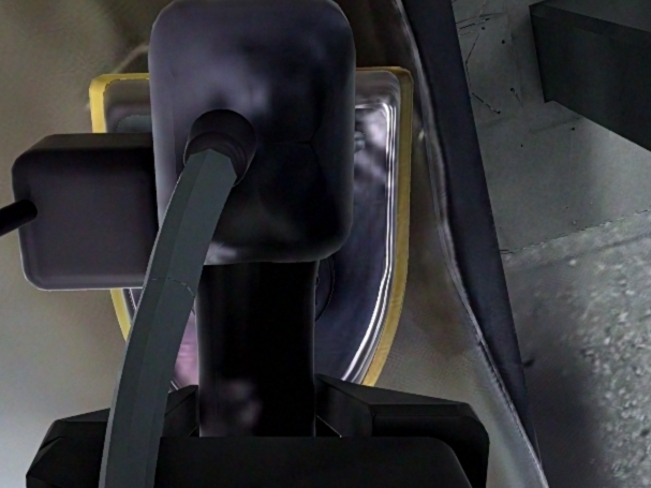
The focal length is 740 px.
The distance of the iron cord near [202, 173] from the surface at [633, 315] is about 1.399m.
As the crow flies, the surface at [192, 262] to the surface at [321, 384] is 0.081m.
The range from the camera to the iron cord near [202, 173] is 0.121m.
The surface at [321, 403] sits 0.183m from the camera.
